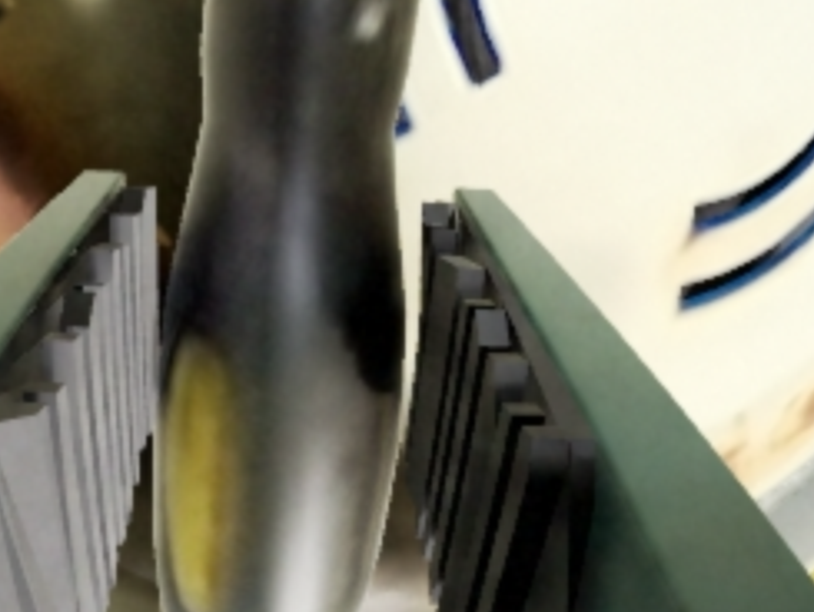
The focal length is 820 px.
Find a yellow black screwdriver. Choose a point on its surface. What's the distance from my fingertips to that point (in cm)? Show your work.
Where the fingertips would meet: at (284, 297), depth ≈ 8.2 cm
Yellow black screwdriver: at (280, 527), depth ≈ 7.9 cm
Ahead = object depth - fingertip depth = 7.9 - 8.2 = -0.3 cm
Right of the fingertips ≈ 0.0 cm
Down from the fingertips ≈ 2.3 cm
Straight-line distance = √(ahead² + right² + down²) = √((-0.3)² + 0.0² + 2.3²) = 2.3 cm
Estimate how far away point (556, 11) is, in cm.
10.1
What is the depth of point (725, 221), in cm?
12.8
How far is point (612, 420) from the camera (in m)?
0.041
